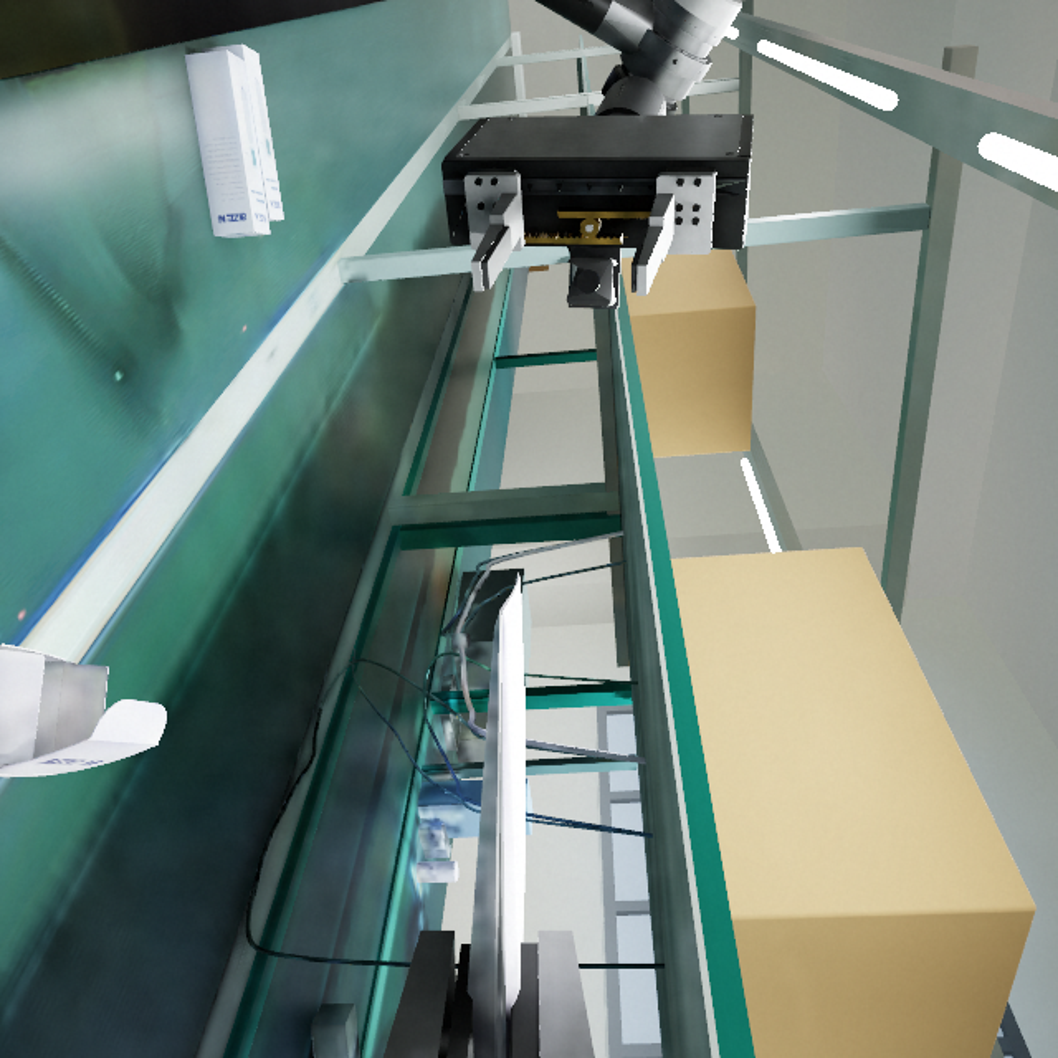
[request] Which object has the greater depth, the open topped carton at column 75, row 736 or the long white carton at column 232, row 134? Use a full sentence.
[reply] Between the open topped carton at column 75, row 736 and the long white carton at column 232, row 134, the one lying at greater depth is the long white carton.
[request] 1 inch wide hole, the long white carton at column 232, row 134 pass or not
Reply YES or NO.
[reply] NO
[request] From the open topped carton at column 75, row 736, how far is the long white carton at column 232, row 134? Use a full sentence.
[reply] The actual distance between the open topped carton at column 75, row 736 and the long white carton at column 232, row 134 is close to 30.5 inches.
